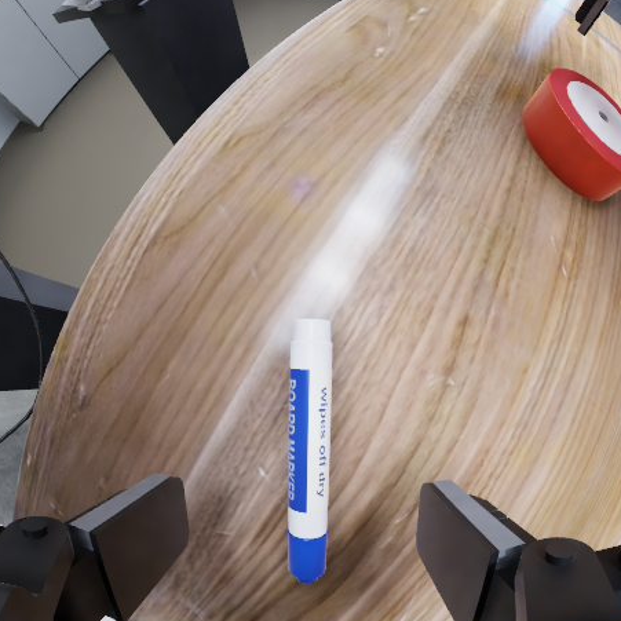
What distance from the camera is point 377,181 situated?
0.14 m

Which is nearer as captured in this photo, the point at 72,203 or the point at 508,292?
the point at 508,292

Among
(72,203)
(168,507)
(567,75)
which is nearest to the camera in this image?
(168,507)

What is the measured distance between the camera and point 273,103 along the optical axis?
156 mm

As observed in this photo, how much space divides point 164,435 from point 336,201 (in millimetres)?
138

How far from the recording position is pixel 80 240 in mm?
1111

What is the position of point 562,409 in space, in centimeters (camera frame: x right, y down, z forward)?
(13.1, 5.1, 12.3)

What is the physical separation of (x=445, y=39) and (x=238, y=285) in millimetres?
239

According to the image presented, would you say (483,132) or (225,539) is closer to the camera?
(225,539)

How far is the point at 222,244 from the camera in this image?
0.471 feet

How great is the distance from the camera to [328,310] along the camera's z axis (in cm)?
13.7

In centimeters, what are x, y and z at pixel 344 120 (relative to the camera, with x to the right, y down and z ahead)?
(1.8, -10.4, 15.2)

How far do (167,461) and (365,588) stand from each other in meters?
0.12

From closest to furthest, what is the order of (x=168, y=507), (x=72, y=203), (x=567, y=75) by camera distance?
(x=168, y=507)
(x=567, y=75)
(x=72, y=203)

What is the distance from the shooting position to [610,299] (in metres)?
0.13

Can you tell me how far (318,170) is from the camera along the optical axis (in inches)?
5.80

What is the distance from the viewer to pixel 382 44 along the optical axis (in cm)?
16.3

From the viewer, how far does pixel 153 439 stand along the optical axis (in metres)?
0.13

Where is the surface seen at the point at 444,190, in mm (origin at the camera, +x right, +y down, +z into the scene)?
(67, -61, 143)

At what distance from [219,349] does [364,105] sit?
152 mm

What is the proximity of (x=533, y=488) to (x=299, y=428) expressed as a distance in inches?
5.08

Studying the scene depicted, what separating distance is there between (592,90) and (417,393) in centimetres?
22.8

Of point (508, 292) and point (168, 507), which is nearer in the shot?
point (168, 507)
